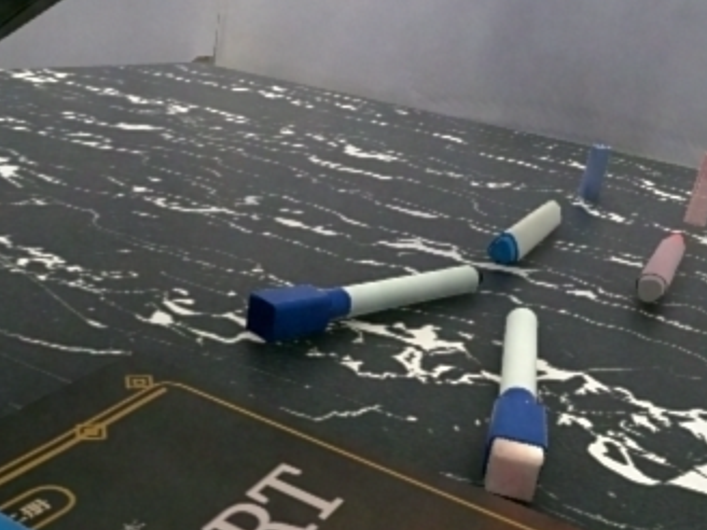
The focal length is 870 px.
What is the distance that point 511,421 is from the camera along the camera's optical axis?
0.657 feet

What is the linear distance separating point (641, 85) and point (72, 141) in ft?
1.505

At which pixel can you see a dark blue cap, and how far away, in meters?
(300, 319), 0.255 meters

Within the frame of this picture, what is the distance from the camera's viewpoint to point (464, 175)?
21.07 inches

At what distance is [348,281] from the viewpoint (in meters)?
0.316

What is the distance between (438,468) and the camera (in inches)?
7.83

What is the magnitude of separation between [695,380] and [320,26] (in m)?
0.658

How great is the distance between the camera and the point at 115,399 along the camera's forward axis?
0.156 m

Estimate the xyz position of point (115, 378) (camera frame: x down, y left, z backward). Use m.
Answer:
(0.022, 0.045, -0.163)

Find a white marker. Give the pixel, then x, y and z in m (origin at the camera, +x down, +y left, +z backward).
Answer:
[410,291], at (0.010, -0.019, -0.294)

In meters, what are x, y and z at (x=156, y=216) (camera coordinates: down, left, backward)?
(-0.018, 0.080, -0.356)

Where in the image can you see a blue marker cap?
[520, 449]

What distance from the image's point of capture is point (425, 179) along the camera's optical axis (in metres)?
0.506

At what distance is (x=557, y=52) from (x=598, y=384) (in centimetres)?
53.2

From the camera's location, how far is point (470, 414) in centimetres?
22.8

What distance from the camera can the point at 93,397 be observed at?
0.511 ft
